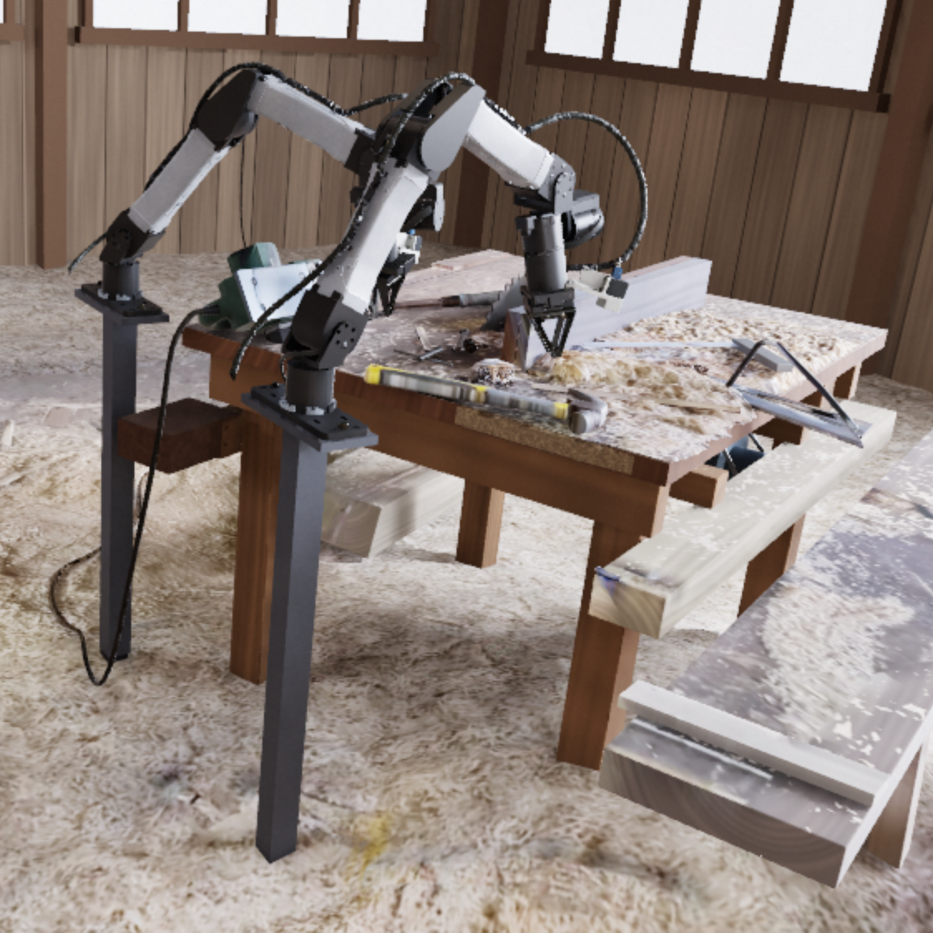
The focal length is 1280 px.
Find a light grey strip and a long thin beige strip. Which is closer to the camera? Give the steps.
Light grey strip: pixel (804, 762), depth: about 120.2 cm
Long thin beige strip: pixel (709, 405), depth: about 182.0 cm
Depths: 120.2 < 182.0
Closer: light grey strip
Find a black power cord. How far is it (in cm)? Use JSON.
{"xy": [110, 666], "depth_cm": 217.7}
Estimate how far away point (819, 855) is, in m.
1.13
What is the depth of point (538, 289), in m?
1.83
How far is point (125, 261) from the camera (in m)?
2.12
